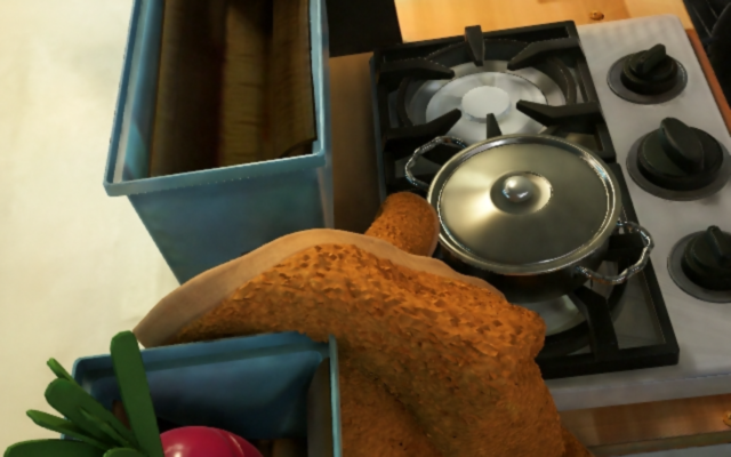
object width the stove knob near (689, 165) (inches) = 1.9
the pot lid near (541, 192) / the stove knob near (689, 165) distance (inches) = 4.3
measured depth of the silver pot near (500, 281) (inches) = 21.1
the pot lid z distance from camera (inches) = 21.6
